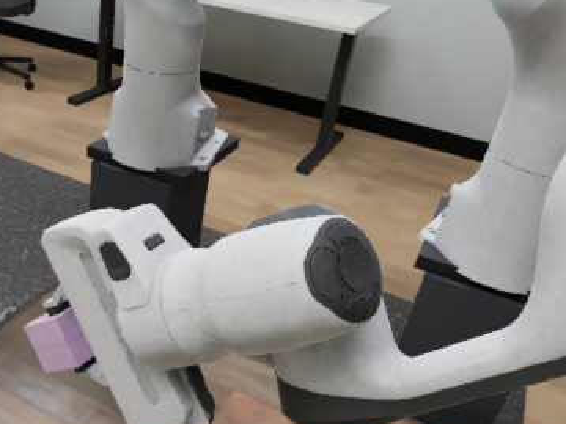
[request] closer to camera: pixel 249,294 or pixel 71,398? Tell me briefly.
[reply] I'd say pixel 249,294.
[request] How far is pixel 533,208 from me, looking through this camera? Roughly is fine. Tell me briefly.
[reply] Somewhere near 75 centimeters.
[request] Work out how far pixel 110,186 is from the camera's viewpoint. Roughly is fine. Tell me briefly.
[reply] 92 centimeters, roughly.
[request] Depth estimate for pixel 113,261, please. Roughly is fine. Tell me briefly.
[reply] It's about 45 centimeters away.
[request] What's the distance from my viewpoint to pixel 209,124? Roughly is fine. Tell me briefly.
[reply] About 99 centimeters from the camera.
